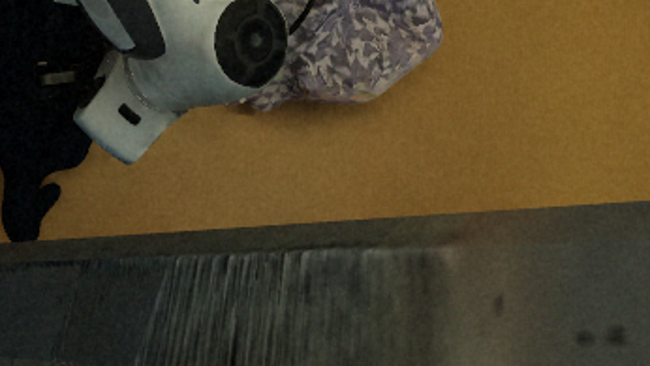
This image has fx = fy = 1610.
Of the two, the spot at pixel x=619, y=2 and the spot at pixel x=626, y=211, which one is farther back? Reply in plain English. The spot at pixel x=619, y=2, by depth.
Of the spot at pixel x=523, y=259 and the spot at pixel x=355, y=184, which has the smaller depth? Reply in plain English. It's the spot at pixel x=523, y=259.
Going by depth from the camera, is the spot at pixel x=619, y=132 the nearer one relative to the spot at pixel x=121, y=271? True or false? false
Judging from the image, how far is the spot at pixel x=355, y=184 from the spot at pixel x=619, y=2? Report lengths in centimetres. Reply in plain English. Close to 45.6 cm.
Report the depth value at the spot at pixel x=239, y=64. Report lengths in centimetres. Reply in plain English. It's about 119.7 cm away.
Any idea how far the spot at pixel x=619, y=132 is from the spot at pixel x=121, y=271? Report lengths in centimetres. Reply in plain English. Straight line: 101.6 cm.
